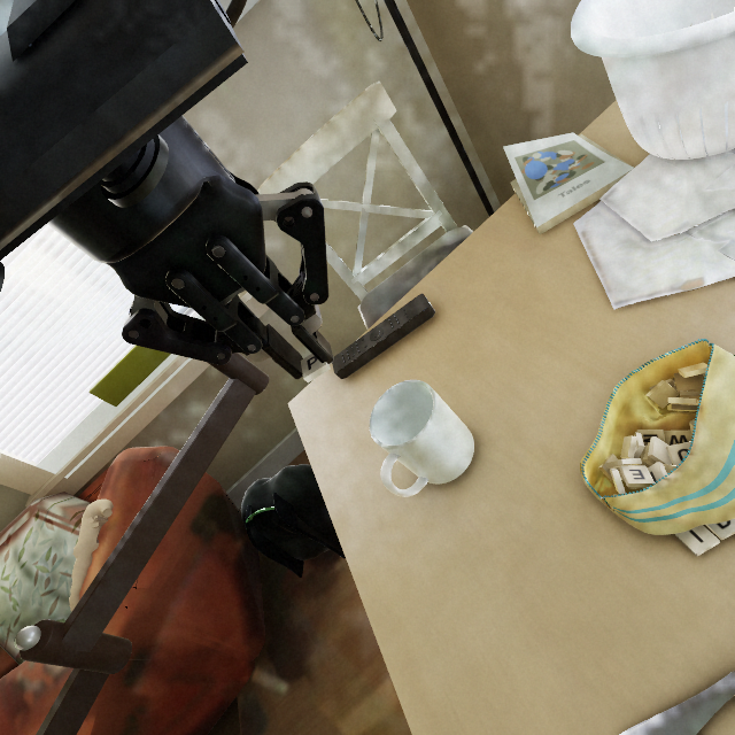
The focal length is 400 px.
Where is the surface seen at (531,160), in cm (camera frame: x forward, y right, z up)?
(65.6, 26.8, 33.9)

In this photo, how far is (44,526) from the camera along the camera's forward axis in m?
1.313

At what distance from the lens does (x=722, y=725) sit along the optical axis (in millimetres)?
246

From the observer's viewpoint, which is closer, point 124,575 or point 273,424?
point 124,575

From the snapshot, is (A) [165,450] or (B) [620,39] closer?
(B) [620,39]

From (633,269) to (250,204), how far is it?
0.455 meters

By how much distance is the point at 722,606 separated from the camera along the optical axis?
0.898 feet

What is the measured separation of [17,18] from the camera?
0.078 metres

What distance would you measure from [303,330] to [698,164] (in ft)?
1.782

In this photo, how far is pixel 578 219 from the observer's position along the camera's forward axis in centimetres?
55.7

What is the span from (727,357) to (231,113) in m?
1.275

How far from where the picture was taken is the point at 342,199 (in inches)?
53.71

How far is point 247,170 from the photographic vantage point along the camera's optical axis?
1.219 m

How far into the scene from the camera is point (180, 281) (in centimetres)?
19.9

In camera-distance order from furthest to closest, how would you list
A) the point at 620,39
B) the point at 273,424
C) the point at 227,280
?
the point at 273,424 > the point at 620,39 > the point at 227,280

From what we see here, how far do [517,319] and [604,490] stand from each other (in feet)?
0.809

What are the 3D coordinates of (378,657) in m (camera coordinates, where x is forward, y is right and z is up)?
(1.119, 0.030, -0.809)
